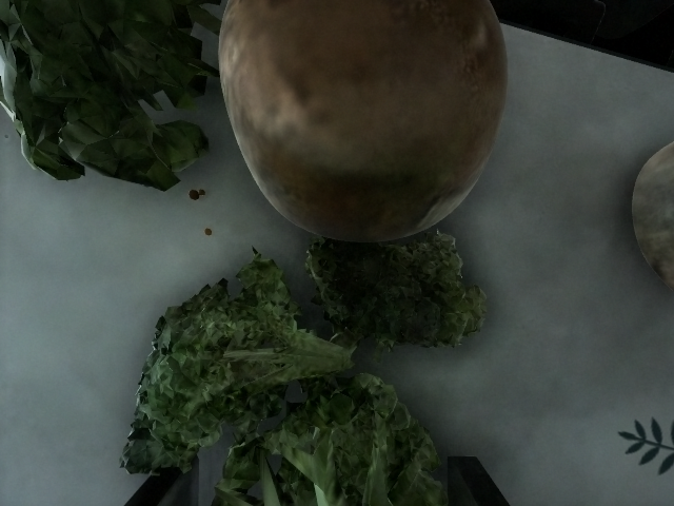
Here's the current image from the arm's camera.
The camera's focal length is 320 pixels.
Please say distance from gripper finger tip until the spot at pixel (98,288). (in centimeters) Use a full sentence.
The Euclidean distance from the gripper fingertips to the spot at pixel (98,288) is 8.4 cm.

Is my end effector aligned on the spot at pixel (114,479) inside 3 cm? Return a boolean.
false

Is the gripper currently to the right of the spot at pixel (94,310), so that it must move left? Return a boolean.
true

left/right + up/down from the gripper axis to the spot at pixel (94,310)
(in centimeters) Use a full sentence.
To center the spot at pixel (94,310) on the tool axis, the gripper moves 6.8 cm to the left and 4.3 cm up.

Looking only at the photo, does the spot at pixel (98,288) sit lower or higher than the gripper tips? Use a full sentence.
In the photo, the spot at pixel (98,288) appears higher than the gripper tips.

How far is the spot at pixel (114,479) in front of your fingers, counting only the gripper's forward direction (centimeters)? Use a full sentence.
The remaining forward travel before the fingers are even with the spot at pixel (114,479) is 0.7 cm.

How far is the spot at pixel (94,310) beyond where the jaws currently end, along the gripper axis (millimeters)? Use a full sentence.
Counting only the direction the gripper points, the spot at pixel (94,310) is ahead of the jaw tips by 8 mm.

